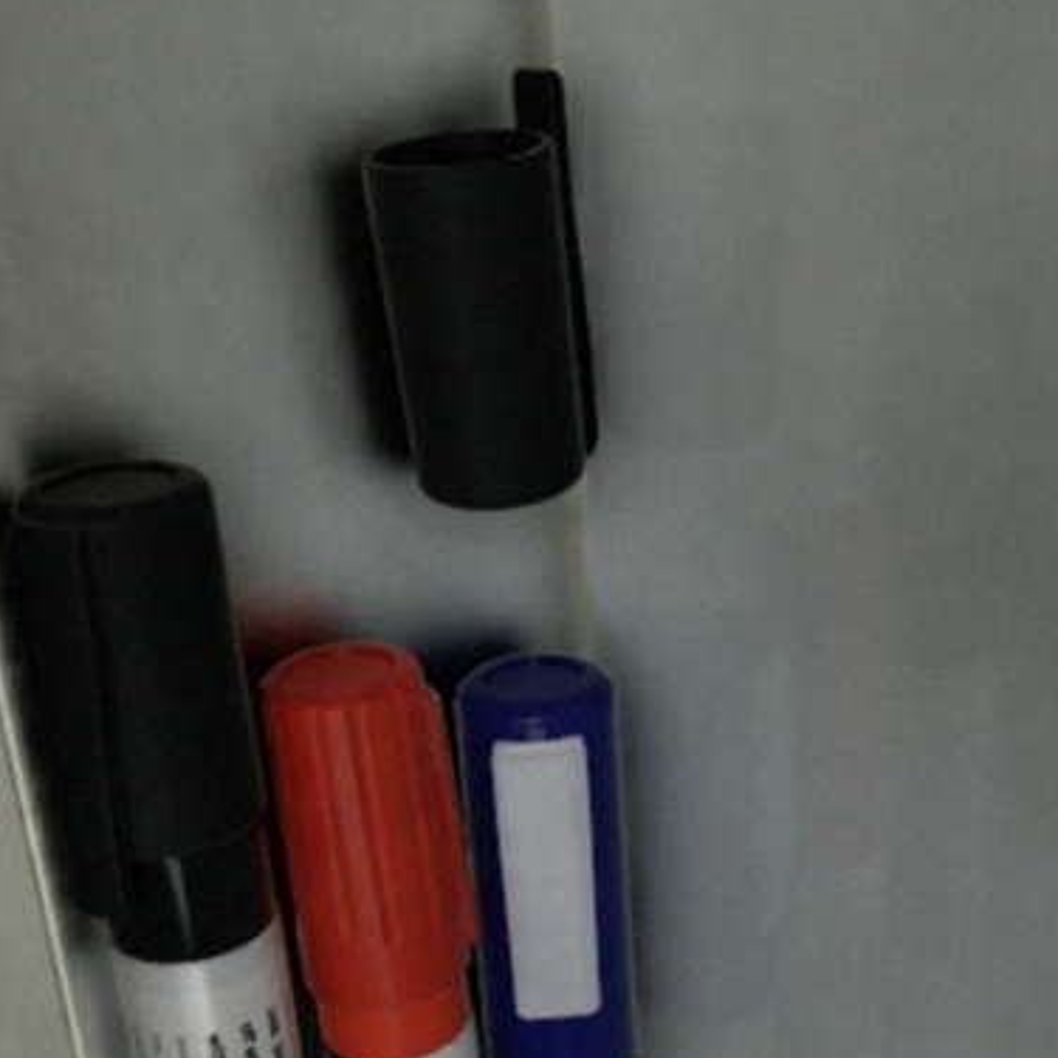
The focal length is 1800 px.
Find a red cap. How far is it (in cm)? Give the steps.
Pixel: (317, 706)
Edges: (340, 643), (401, 1009)
Apparent size = √((401 - 340)² + (1009 - 643)²) = 371 px
Actual size ≈ 3.5 cm
Distance = focal length · actual size / apparent size = 1800 · 3.5 / 371 = 17.0 cm
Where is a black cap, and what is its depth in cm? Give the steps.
Pixel: (148, 782)
Edges: (99, 463), (166, 857)
Apparent size = √((166 - 99)² + (857 - 463)²) = 400 px
Actual size ≈ 3.3 cm
Distance = focal length · actual size / apparent size = 1800 · 3.3 / 400 = 14.8 cm
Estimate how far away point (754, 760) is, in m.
0.17
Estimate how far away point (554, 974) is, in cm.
18.0
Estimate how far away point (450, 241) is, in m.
0.15
